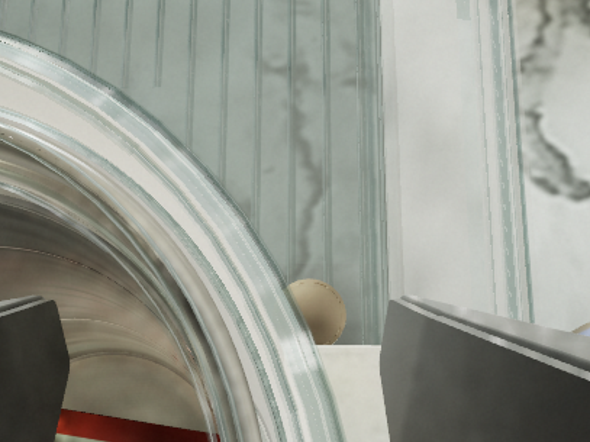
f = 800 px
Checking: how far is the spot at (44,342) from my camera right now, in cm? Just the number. 8.1
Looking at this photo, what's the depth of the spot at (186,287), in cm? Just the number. 8.1
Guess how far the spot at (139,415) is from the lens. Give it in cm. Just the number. 19.8
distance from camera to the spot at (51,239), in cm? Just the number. 11.5
